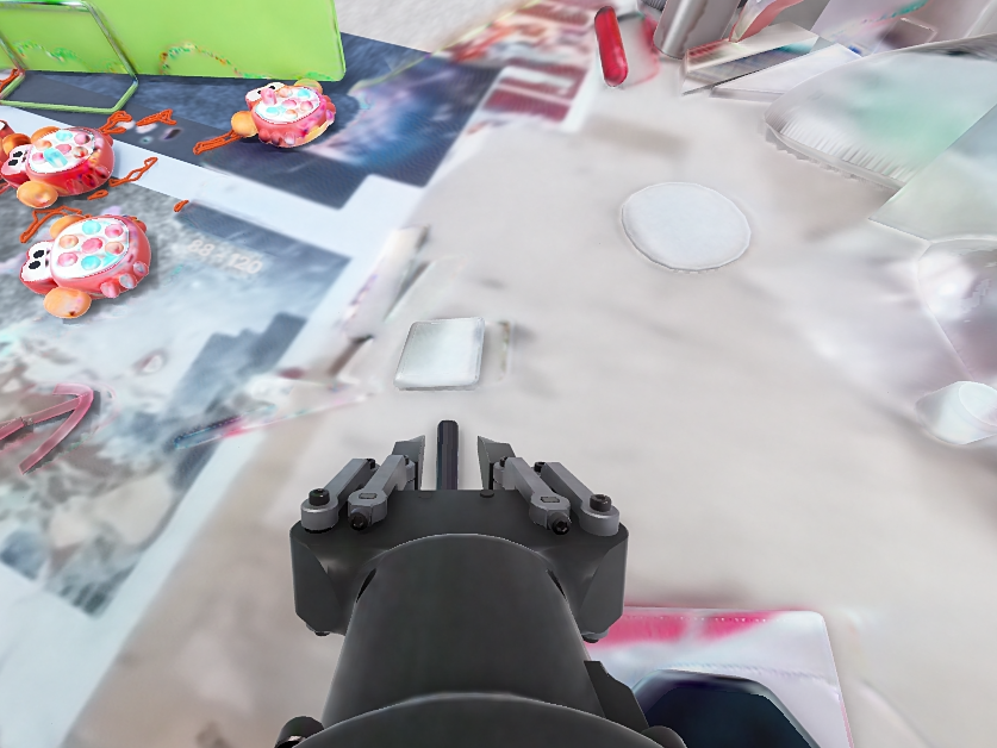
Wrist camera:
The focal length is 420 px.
Prompt: Under 20 cm from my fingertips to the white oval lid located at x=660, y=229? (Y/N)
Response: N

Prompt: How far to the left or right of where the gripper is pointing is the white slab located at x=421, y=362? Use centimeters. Round it.
Response: 2 cm left

Prompt: From the TCP, which is closer: pixel x=36, y=417 or pixel x=455, y=475?
Response: pixel x=455, y=475

Prompt: How far do the fingertips need to slide left or right to match up with pixel x=739, y=248? Use centimeters. Round it.
Response: 27 cm right

